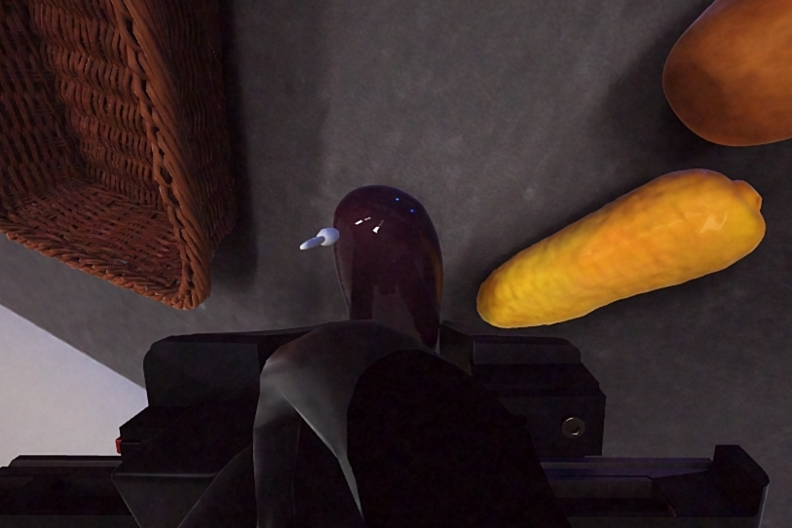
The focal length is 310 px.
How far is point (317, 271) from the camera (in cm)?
24.0
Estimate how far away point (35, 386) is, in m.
0.417
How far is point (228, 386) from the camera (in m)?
0.079
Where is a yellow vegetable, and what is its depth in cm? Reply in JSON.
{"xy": [562, 268], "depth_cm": 14.1}
